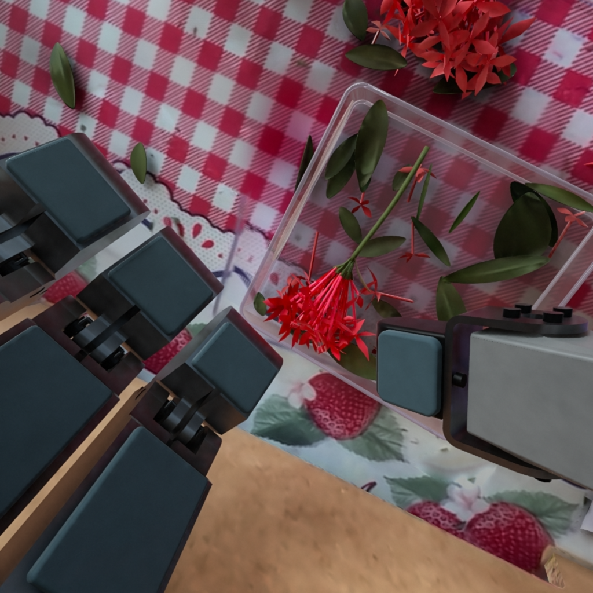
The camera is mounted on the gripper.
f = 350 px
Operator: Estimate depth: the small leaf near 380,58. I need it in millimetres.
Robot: Its depth is about 142 millimetres.
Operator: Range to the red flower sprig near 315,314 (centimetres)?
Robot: It's roughly 15.1 centimetres from the lens.
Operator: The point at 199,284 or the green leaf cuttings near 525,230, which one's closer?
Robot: I'd say the point at 199,284.
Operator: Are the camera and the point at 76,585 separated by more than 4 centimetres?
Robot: Yes.
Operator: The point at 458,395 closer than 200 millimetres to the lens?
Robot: Yes.
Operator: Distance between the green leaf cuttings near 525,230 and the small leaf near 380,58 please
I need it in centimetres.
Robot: That's roughly 9.1 centimetres.
